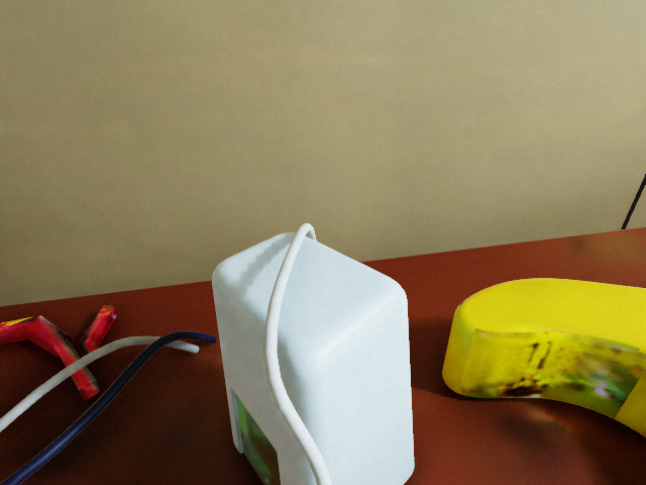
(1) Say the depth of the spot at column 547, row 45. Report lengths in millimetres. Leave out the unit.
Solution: 257
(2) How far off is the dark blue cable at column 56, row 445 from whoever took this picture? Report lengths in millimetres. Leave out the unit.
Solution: 152
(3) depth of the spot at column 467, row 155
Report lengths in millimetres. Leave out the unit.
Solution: 288
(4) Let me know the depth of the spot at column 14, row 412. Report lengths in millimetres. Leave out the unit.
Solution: 173
